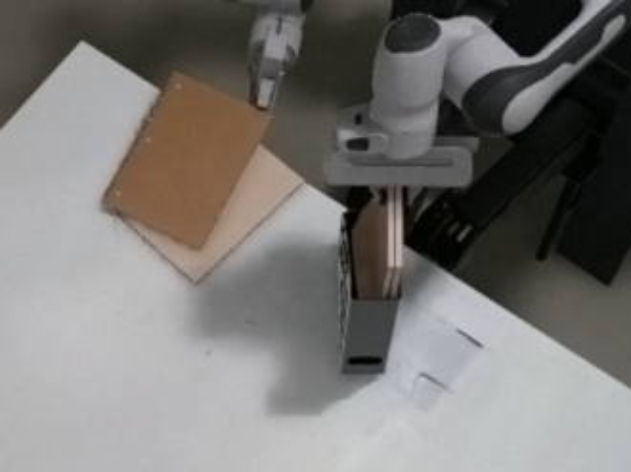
**In this image, is the brown spiral book at (174, 169) narrower than 0.3 ft?**
No.

